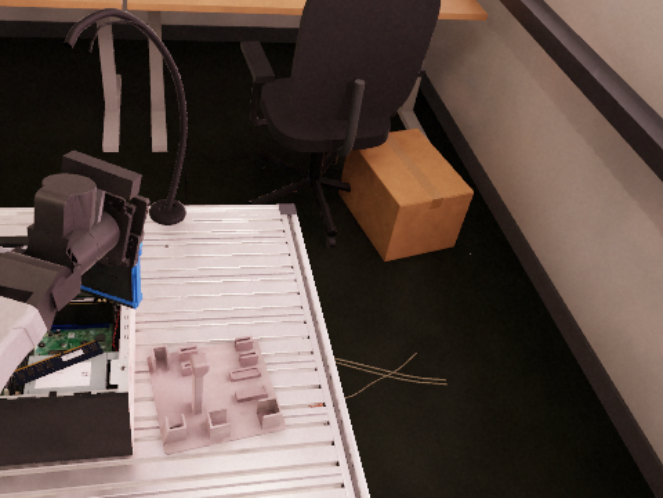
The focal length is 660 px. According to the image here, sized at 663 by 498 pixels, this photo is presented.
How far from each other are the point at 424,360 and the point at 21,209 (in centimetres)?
146.4

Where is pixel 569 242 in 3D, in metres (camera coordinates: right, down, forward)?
(0.890, -0.023, 2.524)

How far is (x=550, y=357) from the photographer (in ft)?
8.130

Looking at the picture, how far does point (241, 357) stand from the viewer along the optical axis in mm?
1241

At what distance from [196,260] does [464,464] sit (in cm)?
116.9

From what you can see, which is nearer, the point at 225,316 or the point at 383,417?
the point at 225,316

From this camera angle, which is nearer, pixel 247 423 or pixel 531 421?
pixel 247 423

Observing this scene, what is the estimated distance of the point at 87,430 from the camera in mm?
1015

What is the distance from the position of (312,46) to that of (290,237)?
2.740ft

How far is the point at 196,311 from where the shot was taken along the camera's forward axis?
1352 millimetres

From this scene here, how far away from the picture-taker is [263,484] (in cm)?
109.5

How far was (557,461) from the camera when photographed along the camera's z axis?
2161 mm

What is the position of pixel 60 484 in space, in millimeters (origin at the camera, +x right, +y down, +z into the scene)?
(-433, 376, 1035)

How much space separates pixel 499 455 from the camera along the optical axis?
2.143 m

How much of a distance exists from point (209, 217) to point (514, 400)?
1332 mm

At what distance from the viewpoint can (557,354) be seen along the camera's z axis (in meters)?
2.493

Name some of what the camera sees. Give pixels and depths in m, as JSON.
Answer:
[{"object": "parts holder tray", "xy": [184, 382], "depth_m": 1.208}, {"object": "memory module", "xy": [50, 367], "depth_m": 1.001}, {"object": "carton", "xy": [413, 215], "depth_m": 2.589}]

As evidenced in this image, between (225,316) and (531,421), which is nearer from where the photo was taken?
(225,316)
